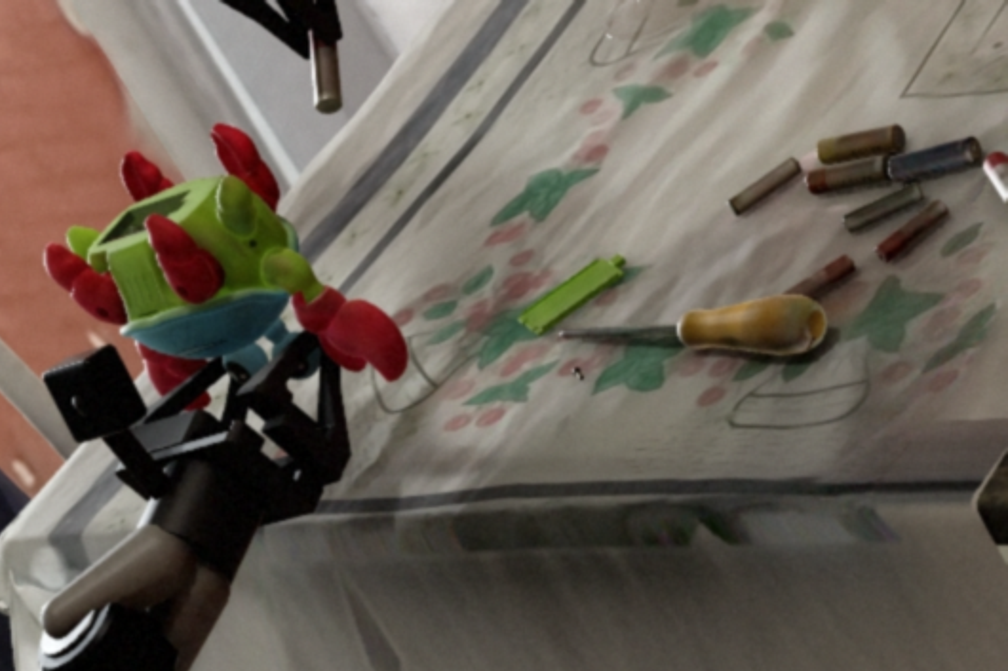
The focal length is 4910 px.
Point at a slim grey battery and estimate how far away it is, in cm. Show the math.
Pixel: (757, 192)
Opposite edges: (730, 210), (798, 163)
Apparent size = √((798 - 730)² + (210 - 163)²) = 83 px
Physical size ≈ 4.5 cm
Depth = focal length × physical size / apparent size = 4910 × 4.5 / 83 = 266.2 cm
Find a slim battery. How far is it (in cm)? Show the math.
Pixel: (921, 227)
Opposite edges: (878, 257), (944, 203)
Apparent size = √((944 - 878)² + (257 - 203)²) = 85 px
Physical size ≈ 4.4 cm
Depth = focal length × physical size / apparent size = 4910 × 4.4 / 85 = 254.2 cm
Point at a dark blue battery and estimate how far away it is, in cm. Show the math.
Pixel: (927, 164)
Opposite edges: (888, 171), (981, 148)
Apparent size = √((981 - 888)² + (171 - 148)²) = 96 px
Physical size ≈ 5.2 cm
Depth = focal length × physical size / apparent size = 4910 × 5.2 / 96 = 266.0 cm
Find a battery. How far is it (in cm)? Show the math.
Pixel: (832, 154)
Opposite edges: (816, 153), (905, 135)
Apparent size = √((905 - 816)² + (153 - 135)²) = 91 px
Physical size ≈ 5.1 cm
Depth = focal length × physical size / apparent size = 4910 × 5.1 / 91 = 275.2 cm
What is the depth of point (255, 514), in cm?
253.0
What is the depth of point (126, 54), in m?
3.956
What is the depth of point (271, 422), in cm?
252.0
